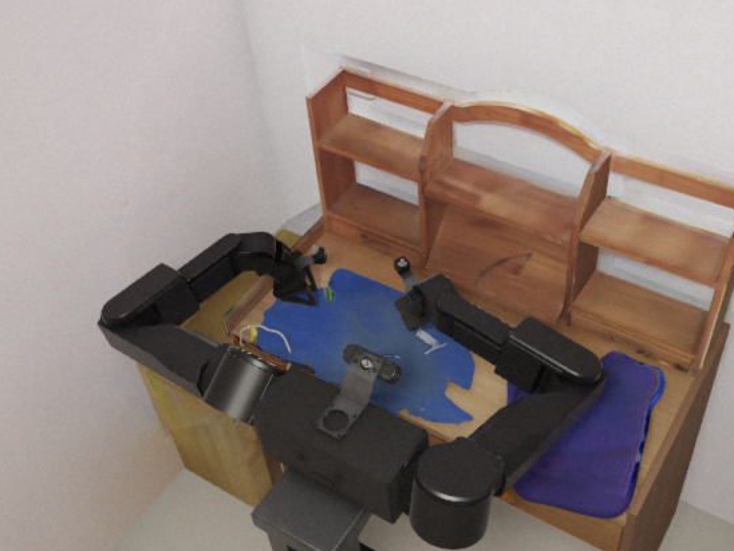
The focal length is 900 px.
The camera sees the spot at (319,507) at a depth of five feet.
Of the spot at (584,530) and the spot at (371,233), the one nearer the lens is the spot at (584,530).
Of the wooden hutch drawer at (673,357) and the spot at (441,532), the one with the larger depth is the wooden hutch drawer at (673,357).
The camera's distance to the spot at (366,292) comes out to seven feet.
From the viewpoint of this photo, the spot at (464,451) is four feet away.
